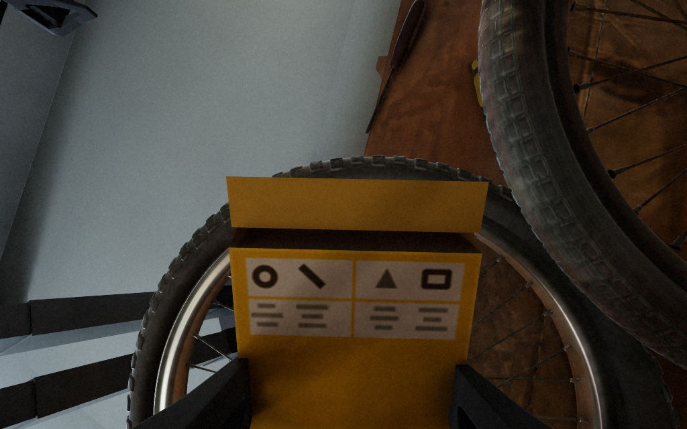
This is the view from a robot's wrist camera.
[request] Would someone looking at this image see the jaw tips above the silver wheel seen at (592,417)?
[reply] Yes.
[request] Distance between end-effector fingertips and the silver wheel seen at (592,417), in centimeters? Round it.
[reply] About 31 centimeters.
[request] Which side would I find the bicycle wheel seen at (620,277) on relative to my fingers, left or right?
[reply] Right.
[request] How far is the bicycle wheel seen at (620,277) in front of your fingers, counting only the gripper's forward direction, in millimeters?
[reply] About 92 millimeters.
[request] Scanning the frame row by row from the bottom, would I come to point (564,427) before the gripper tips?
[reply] Yes.
